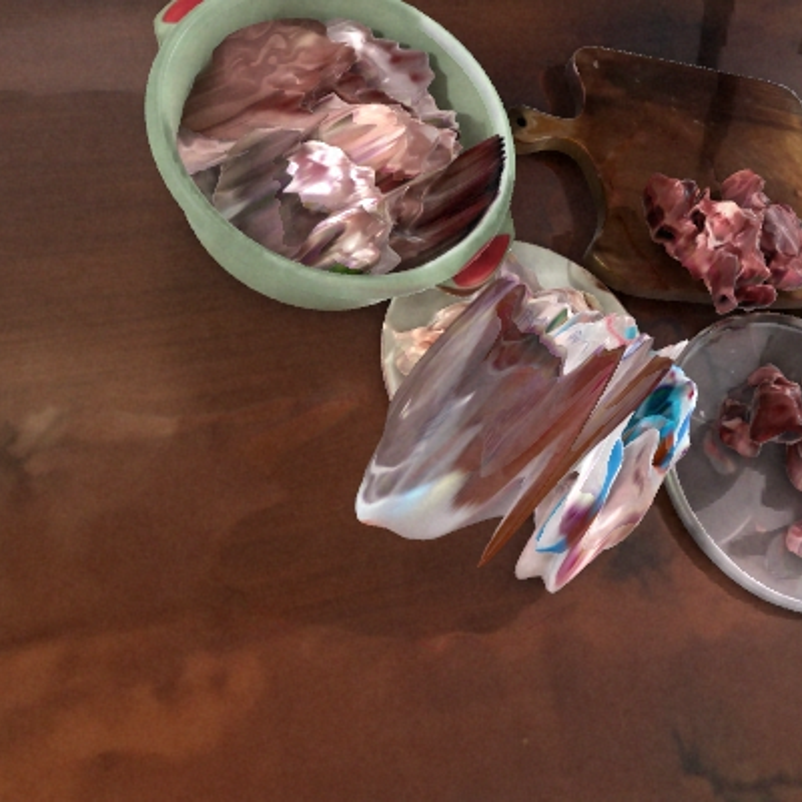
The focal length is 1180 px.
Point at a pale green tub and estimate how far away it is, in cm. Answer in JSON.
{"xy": [458, 273], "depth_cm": 88.6}
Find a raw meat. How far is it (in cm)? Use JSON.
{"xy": [397, 133], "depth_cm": 88.6}
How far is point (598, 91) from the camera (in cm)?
111.8
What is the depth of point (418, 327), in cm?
96.9
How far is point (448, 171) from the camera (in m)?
0.945
